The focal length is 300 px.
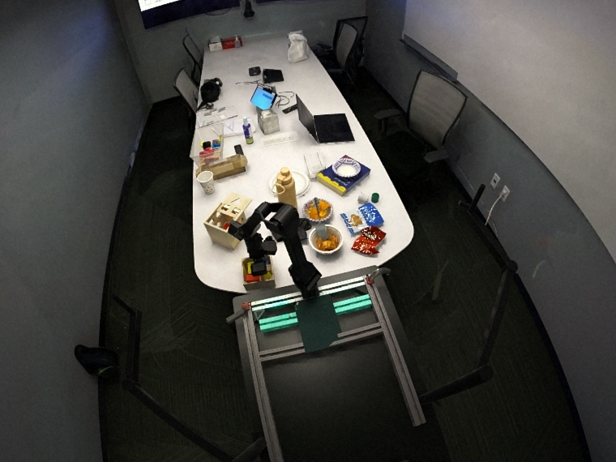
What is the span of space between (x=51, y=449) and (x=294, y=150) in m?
2.28

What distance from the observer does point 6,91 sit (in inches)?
41.18

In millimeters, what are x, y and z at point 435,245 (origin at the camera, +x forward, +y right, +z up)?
(2253, 1005, -118)

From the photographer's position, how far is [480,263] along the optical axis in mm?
2127

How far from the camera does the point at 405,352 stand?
981 millimetres

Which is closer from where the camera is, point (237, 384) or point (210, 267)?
point (210, 267)

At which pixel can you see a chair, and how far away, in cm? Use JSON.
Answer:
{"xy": [443, 106], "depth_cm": 200.9}

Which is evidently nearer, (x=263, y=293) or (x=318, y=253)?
(x=263, y=293)

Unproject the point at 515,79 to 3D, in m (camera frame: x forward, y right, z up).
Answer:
(1.516, 1.381, 1.010)

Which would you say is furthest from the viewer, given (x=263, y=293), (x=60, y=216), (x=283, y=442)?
(x=60, y=216)

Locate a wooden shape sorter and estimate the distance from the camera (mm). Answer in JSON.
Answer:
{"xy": [229, 241], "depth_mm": 1343}

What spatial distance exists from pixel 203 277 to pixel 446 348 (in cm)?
155.7

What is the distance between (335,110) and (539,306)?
210.5cm

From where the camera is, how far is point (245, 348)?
101.4 centimetres

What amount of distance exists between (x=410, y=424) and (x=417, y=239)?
5.473 feet

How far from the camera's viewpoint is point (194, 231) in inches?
58.22

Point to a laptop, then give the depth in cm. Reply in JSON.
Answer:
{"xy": [331, 124], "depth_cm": 196.9}

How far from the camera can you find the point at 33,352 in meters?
1.08

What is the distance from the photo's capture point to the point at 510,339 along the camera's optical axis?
173.6cm

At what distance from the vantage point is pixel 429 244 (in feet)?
7.43
